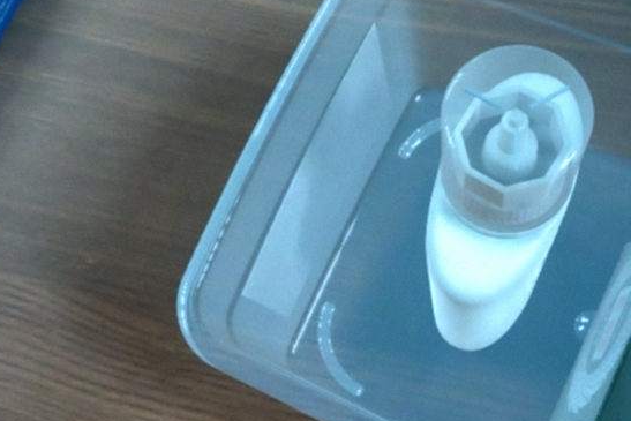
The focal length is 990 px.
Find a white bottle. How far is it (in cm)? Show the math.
Location: (472, 317)
Edges: (425, 237), (542, 265)
Span in pixels = √((542 - 425)² + (265 - 237)²) = 120 px
Physical span ≈ 2.9 cm
Distance from the camera = focal length · physical span / span in pixels = 990 · 2.9 / 120 = 23.9 cm
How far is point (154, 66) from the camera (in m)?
0.370
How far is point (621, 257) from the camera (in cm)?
31.6
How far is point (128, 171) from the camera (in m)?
0.362
